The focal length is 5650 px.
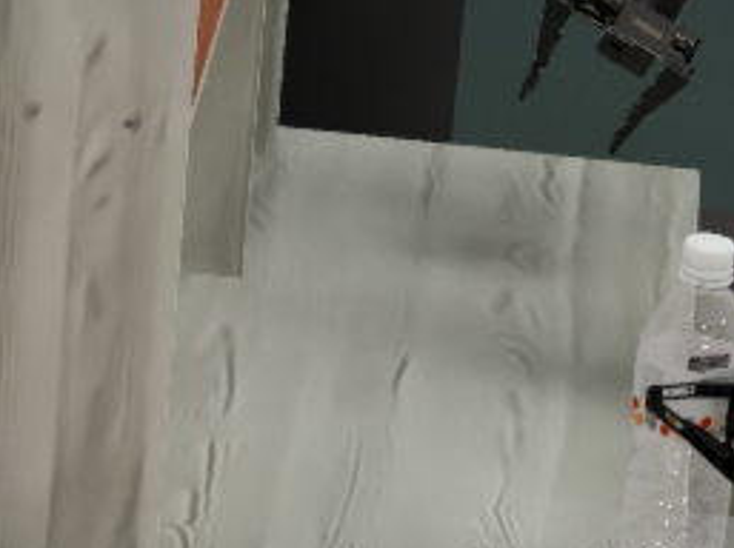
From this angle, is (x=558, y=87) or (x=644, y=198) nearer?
(x=644, y=198)

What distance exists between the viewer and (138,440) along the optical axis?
11.125 feet

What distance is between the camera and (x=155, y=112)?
10.872ft

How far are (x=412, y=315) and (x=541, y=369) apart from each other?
4.74 inches

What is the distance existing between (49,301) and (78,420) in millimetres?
79

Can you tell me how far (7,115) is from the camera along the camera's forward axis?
331.9 centimetres

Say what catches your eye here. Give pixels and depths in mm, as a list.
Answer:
- clear water bottle [669,469]: 3535 mm

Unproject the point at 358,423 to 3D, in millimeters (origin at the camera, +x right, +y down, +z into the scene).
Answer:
(-6, 100, 3786)

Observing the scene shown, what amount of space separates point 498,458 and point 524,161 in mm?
581

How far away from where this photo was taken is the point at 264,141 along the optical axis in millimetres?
4246

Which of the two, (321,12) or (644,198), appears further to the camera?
(321,12)

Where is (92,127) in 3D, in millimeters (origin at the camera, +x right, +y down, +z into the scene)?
(-161, -86, 3319)

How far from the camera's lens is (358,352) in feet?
12.81

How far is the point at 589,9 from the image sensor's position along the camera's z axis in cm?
402.0

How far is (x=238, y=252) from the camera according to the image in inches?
157.76

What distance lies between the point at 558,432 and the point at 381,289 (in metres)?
0.26

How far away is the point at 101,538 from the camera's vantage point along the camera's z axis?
341.6cm
